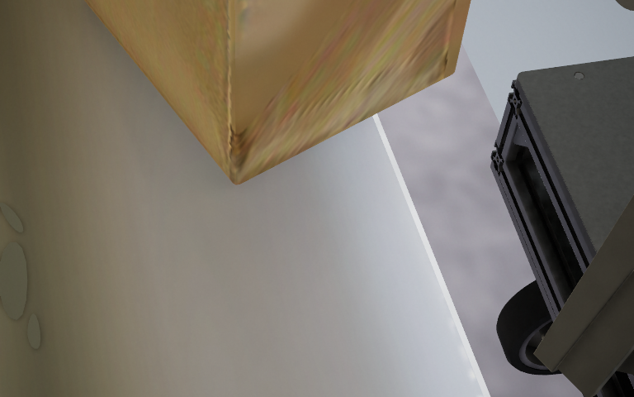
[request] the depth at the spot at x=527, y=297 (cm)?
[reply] 121.2
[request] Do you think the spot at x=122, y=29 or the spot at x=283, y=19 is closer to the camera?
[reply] spot at x=283, y=19
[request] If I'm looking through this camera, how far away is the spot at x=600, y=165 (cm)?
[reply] 99.4
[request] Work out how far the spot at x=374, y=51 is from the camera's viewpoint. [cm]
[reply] 39.5
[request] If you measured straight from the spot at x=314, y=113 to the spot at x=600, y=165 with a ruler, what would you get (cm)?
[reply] 64.7
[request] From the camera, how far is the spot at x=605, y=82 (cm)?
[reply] 105.5
